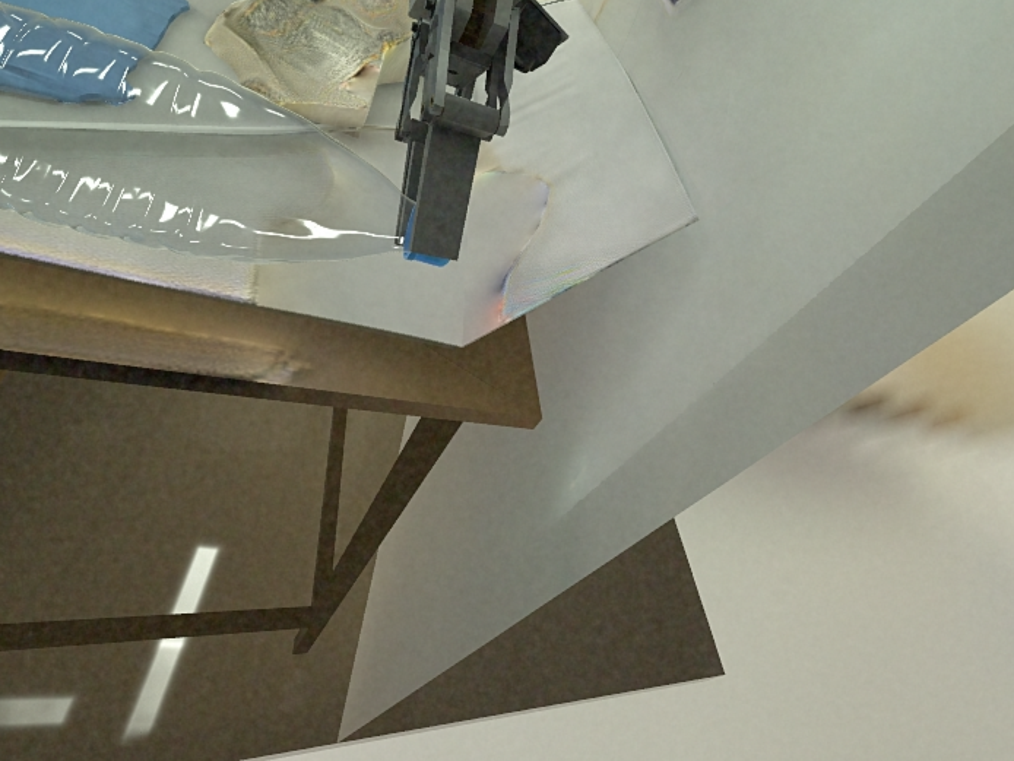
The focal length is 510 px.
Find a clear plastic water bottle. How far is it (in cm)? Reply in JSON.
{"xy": [105, 101], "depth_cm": 18.0}
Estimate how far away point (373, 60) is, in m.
0.531
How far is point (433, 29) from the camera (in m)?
0.229
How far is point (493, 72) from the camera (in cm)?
24.3
